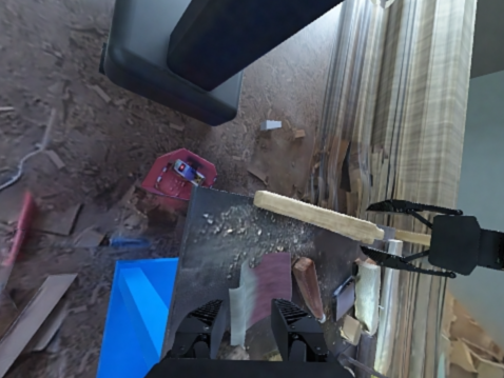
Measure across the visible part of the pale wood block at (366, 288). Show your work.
Physical size: about 17.4 cm
Edges: (366, 262), (366, 333)
Size in the image = 333 - 262 = 71 px
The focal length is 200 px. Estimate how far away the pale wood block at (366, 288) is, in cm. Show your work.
Depth = focal length * physical size / size in the image = 200 * 17.4 / 71 = 49.0 cm
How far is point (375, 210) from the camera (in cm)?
36.5
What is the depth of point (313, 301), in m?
0.331
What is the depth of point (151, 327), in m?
0.466
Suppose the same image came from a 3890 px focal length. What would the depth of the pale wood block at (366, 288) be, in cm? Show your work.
Depth = focal length * physical size / size in the image = 3890 * 17.4 / 71 = 953.3 cm
